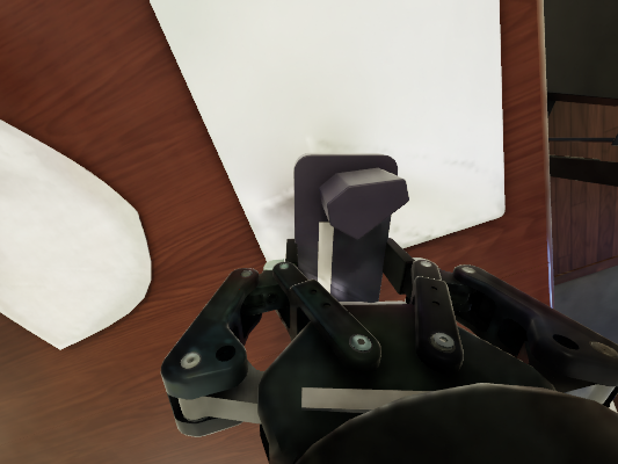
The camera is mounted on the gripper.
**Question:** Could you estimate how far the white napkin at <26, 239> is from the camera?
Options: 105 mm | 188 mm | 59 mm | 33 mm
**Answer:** 188 mm

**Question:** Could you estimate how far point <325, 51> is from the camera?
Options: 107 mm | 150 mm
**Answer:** 150 mm

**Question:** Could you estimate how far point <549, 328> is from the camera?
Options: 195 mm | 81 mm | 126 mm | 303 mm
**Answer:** 81 mm

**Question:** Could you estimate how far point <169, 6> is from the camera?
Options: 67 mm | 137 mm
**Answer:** 137 mm

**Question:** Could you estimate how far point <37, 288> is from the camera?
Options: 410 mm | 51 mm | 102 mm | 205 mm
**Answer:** 205 mm

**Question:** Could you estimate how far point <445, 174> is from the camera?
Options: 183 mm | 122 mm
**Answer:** 183 mm

